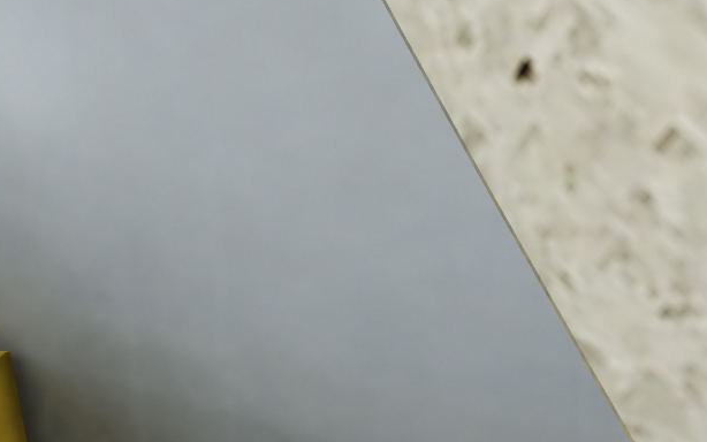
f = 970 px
Which is closer to where the photo was taken from, the surface at (342, 261) or the surface at (36, 341)?
the surface at (342, 261)
Which is closer to where the photo was taken from, the surface at (686, 261) or the surface at (270, 386)?
the surface at (270, 386)
Give the 3D distance separating the surface at (6, 374) and the surface at (342, 261).
approx. 4 cm
